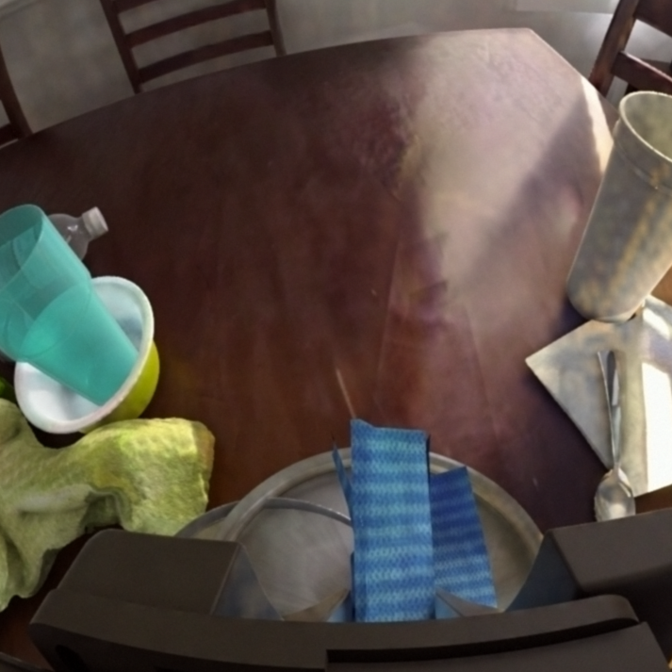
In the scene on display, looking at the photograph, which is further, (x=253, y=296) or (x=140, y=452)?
(x=253, y=296)

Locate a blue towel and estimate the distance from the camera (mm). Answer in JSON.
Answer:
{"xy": [417, 539], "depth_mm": 129}

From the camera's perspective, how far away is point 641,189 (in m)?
0.238

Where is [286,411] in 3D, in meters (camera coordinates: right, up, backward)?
(-0.038, -0.057, -0.356)

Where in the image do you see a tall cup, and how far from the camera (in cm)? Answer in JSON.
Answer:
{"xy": [666, 168], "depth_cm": 21.2}

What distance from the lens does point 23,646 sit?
0.272 m

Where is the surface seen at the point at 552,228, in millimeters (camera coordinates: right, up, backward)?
(207, 103, -419)

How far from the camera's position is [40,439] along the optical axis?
0.364 metres

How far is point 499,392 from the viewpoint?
34.4 centimetres

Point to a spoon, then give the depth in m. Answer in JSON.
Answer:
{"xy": [609, 488], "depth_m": 0.292}

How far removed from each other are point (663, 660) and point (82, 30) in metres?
1.427

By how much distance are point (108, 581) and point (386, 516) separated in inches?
4.07

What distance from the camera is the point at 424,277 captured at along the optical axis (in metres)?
0.405

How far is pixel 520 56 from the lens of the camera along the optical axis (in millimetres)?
598

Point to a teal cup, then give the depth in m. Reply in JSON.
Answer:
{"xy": [77, 342], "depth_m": 0.293}

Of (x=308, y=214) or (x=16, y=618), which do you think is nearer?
(x=16, y=618)

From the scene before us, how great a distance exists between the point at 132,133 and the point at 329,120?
0.279 meters

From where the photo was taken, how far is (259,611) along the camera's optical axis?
52 mm

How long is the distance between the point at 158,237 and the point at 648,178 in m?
0.437

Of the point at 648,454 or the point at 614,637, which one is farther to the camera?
the point at 648,454

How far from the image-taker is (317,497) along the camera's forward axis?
244 mm
